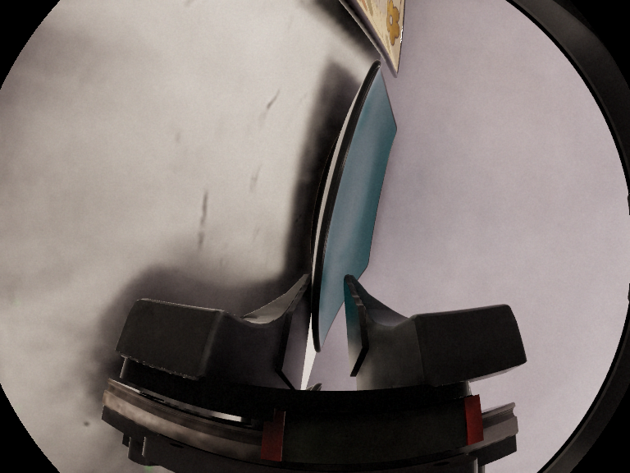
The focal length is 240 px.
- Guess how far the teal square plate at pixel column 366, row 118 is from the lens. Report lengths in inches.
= 5.9
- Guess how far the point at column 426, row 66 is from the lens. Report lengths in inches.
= 9.3
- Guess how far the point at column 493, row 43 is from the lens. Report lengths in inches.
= 7.3
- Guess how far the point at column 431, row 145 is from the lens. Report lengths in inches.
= 10.0
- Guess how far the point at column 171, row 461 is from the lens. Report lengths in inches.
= 0.7
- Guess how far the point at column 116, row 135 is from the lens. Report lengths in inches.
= 1.2
